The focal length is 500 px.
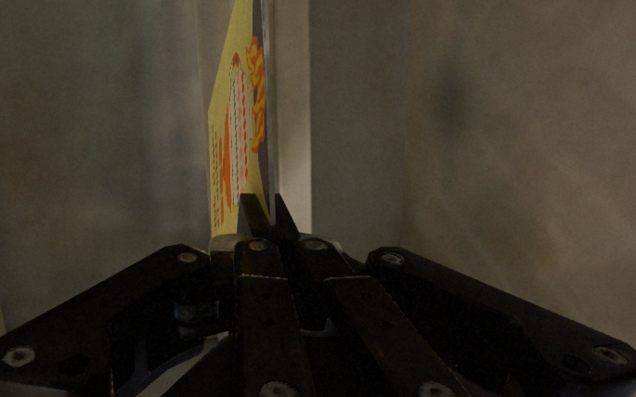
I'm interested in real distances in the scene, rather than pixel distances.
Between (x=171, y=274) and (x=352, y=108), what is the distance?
2.101 ft

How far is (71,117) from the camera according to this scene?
1.995 feet

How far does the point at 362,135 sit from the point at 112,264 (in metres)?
0.392

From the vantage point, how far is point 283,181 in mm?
297

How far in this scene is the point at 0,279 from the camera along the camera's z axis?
1.990 ft

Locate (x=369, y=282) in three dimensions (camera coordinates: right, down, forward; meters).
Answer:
(0.010, 0.018, 0.110)

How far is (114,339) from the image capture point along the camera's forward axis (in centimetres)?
9.3

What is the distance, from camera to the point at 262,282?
104mm

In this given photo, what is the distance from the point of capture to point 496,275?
0.589 metres

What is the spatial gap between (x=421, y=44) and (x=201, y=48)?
0.286m

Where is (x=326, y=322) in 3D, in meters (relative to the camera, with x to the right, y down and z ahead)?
(0.001, 0.027, 0.108)

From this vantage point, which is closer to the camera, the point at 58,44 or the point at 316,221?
the point at 58,44

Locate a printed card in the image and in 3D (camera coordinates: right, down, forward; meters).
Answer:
(242,107), at (-0.029, -0.034, 0.192)

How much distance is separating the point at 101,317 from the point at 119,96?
59.5 cm

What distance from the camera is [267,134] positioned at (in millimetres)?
153

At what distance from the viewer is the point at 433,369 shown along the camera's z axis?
8.7 cm

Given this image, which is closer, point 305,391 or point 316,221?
point 305,391
